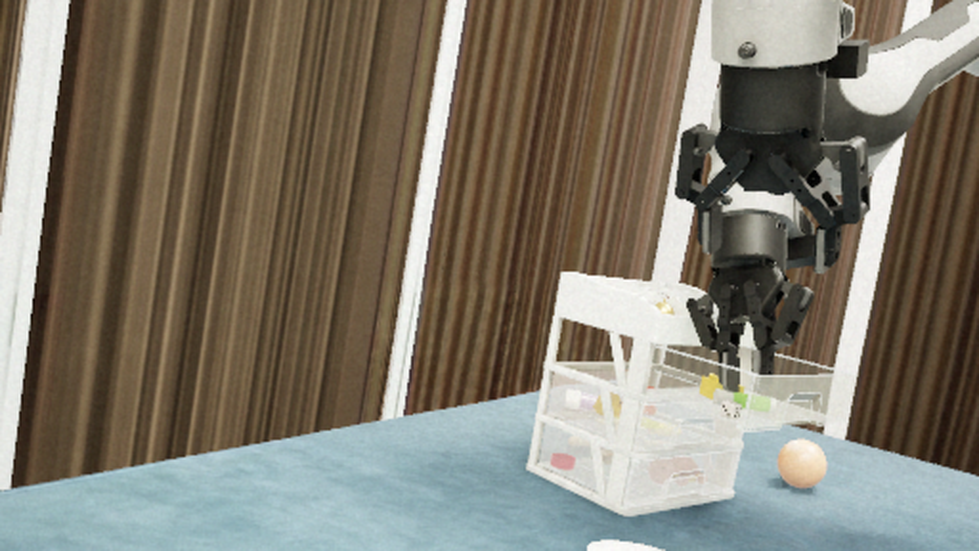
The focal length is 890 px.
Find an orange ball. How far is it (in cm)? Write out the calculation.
Position in the image: (798, 463)
Edges: (778, 463), (825, 463)
Size in pixels = 825 - 778 = 47 px
True size ≈ 5.8 cm
Depth = focal length · true size / size in pixels = 890 · 5.8 / 47 = 109.8 cm
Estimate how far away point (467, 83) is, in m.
1.53
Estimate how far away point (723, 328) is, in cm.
89.7
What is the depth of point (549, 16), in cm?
158.1
